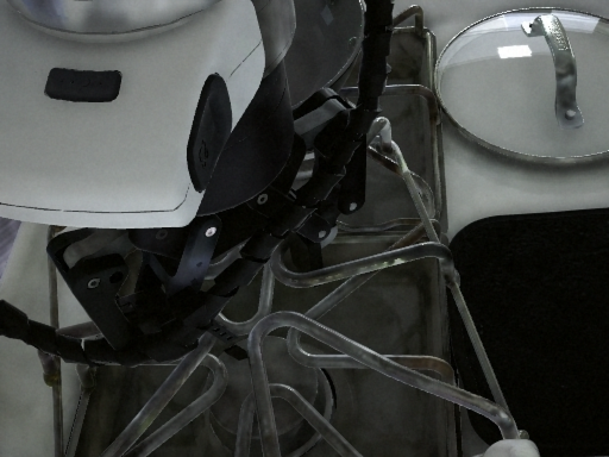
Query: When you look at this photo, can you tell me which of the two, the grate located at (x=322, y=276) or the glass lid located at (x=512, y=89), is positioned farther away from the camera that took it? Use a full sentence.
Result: Seen from the camera, of the grate located at (x=322, y=276) and the glass lid located at (x=512, y=89) the further one is the glass lid.
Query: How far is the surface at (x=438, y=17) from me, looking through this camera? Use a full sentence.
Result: From the viewpoint of this photo, the surface at (x=438, y=17) is 68 centimetres away.
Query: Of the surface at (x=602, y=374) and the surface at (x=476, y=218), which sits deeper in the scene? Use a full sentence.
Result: Between the surface at (x=602, y=374) and the surface at (x=476, y=218), the more distant from the lens is the surface at (x=476, y=218).
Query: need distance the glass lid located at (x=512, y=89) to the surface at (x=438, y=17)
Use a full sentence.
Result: The direct distance between the glass lid located at (x=512, y=89) and the surface at (x=438, y=17) works out to 12 centimetres.
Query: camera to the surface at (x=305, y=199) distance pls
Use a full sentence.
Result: From where the picture was taken, the surface at (x=305, y=199) is about 33 centimetres away.
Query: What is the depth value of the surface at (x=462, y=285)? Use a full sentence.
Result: From the viewpoint of this photo, the surface at (x=462, y=285) is 49 centimetres away.
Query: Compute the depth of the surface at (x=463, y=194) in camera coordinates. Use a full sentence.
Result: The z-distance from the camera to the surface at (x=463, y=194) is 55 centimetres.
